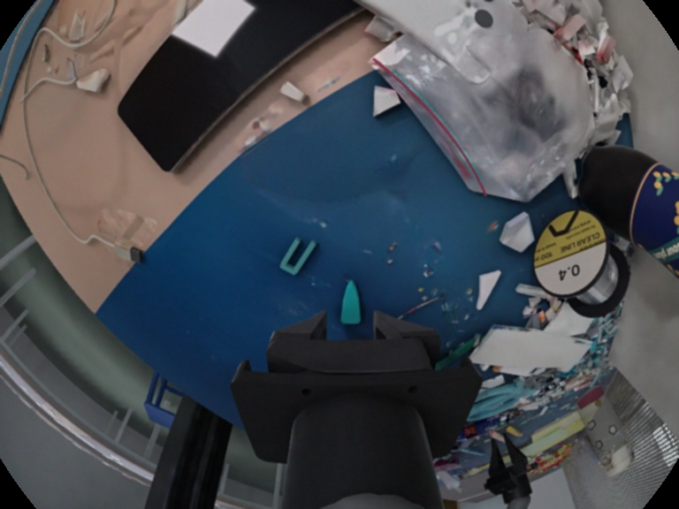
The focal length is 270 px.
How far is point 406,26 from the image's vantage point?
10.0 centimetres

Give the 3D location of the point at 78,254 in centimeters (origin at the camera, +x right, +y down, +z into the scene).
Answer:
(-27.3, 0.0, 19.2)

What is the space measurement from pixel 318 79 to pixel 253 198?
8.4 cm

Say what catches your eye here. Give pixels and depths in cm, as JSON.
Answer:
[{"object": "spool", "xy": [566, 272], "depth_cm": 14.2}, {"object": "black phone", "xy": [192, 85], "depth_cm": 12.3}, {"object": "clear plastic bag", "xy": [513, 136], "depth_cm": 12.5}, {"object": "white sheet", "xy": [507, 353], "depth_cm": 22.1}, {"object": "blue stool", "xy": [167, 419], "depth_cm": 105.0}, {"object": "white angular scrap", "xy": [514, 231], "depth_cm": 16.9}]

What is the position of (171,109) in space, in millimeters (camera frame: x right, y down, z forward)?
(-104, -89, 129)

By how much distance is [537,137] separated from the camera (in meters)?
0.12

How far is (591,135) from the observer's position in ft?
0.39

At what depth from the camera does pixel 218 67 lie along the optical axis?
4.68 inches

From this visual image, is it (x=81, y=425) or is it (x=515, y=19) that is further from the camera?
(x=81, y=425)

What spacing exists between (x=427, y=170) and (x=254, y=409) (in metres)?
0.16

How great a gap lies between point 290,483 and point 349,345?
6.3cm

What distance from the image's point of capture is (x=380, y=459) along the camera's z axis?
0.06 metres

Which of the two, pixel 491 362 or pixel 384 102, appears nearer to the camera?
pixel 384 102

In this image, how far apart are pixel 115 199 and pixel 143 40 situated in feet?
0.41

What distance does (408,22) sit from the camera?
0.322 ft

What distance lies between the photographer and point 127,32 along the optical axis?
10.1 centimetres

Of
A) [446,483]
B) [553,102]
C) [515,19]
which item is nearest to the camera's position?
[515,19]

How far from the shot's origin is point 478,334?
0.740ft
